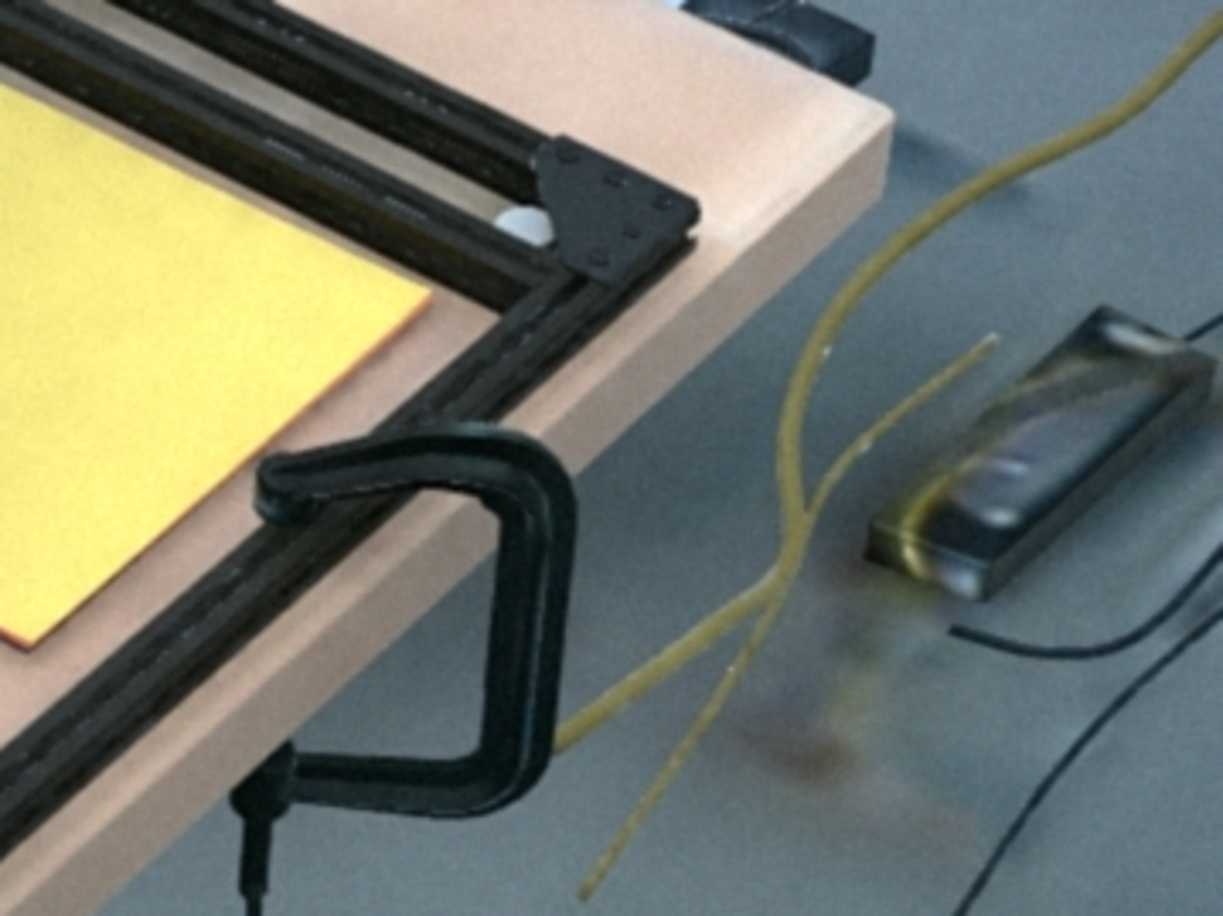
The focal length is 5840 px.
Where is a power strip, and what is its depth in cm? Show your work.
Position in the image: (948, 509)
Endpoints: (991, 406), (1087, 510)
Size in pixels = sqrt((1087 - 991)^2 + (510 - 406)^2) = 142 px
Real size: about 8.1 cm
Depth = focal length * real size / size in pixels = 5840 * 8.1 / 142 = 333.1 cm
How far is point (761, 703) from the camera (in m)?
3.062
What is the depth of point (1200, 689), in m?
3.096
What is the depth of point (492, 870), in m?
2.954
